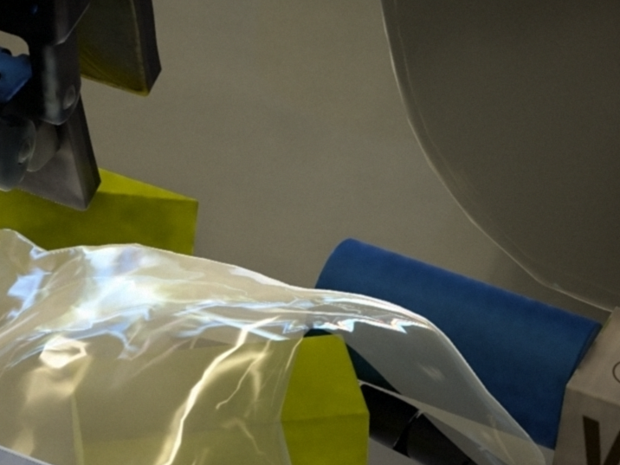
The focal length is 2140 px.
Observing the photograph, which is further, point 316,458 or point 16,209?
point 16,209

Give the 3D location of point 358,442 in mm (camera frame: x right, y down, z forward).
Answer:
(10, 42, 432)

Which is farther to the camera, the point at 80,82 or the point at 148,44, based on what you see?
the point at 148,44

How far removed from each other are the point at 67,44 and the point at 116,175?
0.081 meters

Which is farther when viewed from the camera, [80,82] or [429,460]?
[429,460]

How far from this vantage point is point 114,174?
486mm

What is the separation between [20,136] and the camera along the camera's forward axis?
0.399m

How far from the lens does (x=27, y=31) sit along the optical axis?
39.8 cm

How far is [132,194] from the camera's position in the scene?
1.572 feet

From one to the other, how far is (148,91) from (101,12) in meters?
0.025

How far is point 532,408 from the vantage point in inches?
17.54

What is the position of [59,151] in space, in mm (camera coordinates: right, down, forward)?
(-51, -17, 437)

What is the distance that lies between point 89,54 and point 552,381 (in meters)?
0.122

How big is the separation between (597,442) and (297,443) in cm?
6.3

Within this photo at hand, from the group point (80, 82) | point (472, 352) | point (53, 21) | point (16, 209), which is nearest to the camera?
point (53, 21)

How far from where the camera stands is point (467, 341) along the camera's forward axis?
1.473 ft

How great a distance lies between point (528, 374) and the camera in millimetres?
445

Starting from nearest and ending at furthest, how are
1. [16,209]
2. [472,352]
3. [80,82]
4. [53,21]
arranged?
[53,21] < [80,82] < [472,352] < [16,209]

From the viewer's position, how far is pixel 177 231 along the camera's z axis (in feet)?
1.588

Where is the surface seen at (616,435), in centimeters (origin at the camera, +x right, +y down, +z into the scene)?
(6.3, 4.2, 43.9)

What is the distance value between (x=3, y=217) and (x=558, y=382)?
131 millimetres

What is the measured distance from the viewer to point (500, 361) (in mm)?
446
